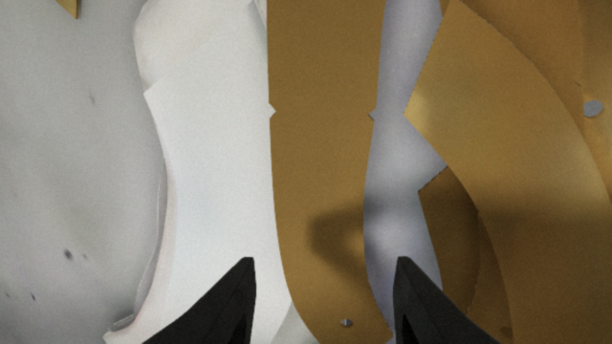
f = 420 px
Between the point at column 149, row 182 and the point at column 265, row 73, the one lying at greater depth is the point at column 149, row 182.
Of the point at column 479, row 82 and the point at column 270, row 179, the one farther from the camera is the point at column 270, row 179.
The range from the camera to the point at column 292, row 257 is 0.14 m.
Of the point at column 27, row 325 and the point at column 308, row 220, the one with the larger depth is the point at column 27, row 325.
Measured point to point, the point at column 149, row 182 and the point at column 265, row 73 are 0.09 m apart.
A straight line from the point at column 270, row 179 to the point at column 292, row 257 would be 0.03 m long.
